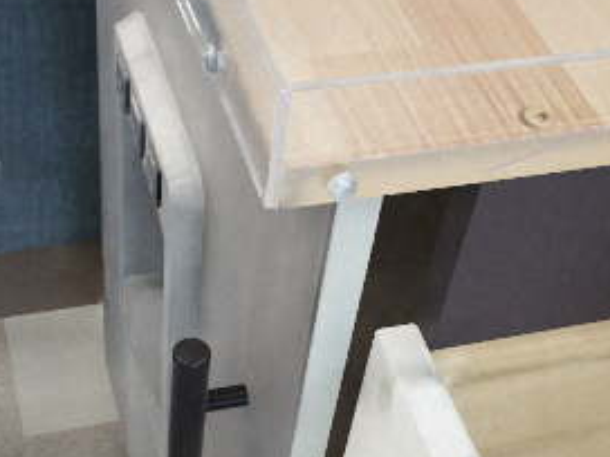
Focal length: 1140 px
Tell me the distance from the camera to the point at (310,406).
32.7 centimeters
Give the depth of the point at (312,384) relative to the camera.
31.9 centimeters
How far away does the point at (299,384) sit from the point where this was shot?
32.2 centimeters
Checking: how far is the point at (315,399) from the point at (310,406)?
0.3 centimeters
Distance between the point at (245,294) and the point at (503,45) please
13.0 centimeters
